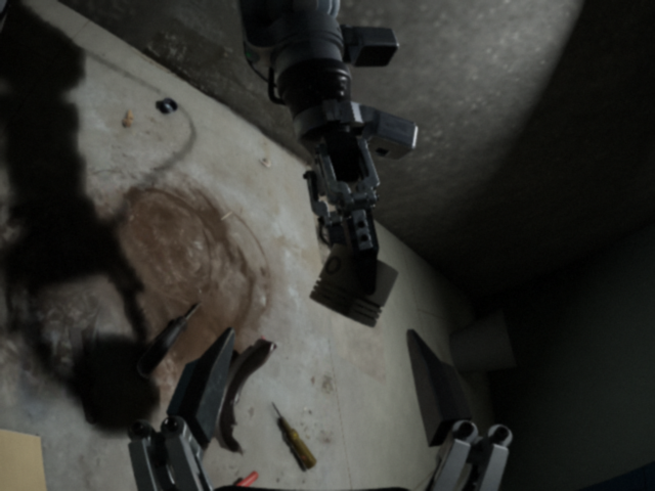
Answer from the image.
Q: How much larger is the depth of the black screwdriver seen at (170, 335) than that of the piston seen at (356, 304)? Give it in centimeters. Just the number.
A: 7.9
Q: How much larger is the depth of pixel (477, 402) than that of pixel (497, 449)? Give it in centimeters. Just the number.
A: 139.6
Q: How much larger is the depth of the yellow screwdriver seen at (299, 450) than that of pixel (358, 230)? Give it in centimeters. Just the number.
A: 17.7
Q: How much larger is the depth of pixel (393, 242) than that of pixel (266, 2)? Give it in centimeters. Just the number.
A: 92.3
Q: Tell me how far into the scene pixel (282, 68) sits, measured from the camera. Give it in centimeters. Just the number.
A: 25.3
Q: how far apart the piston seen at (356, 304) and pixel (266, 2)
Give it in centimeters. Just the number.
A: 29.0
Q: Let me know the depth of pixel (377, 112). Give it in centimeters. Just the number.
A: 26.2
Q: Any idea how far the black screwdriver seen at (170, 335) is from the yellow screwdriver seen at (299, 450)? Give it in centimeters. Just the number.
A: 25.8
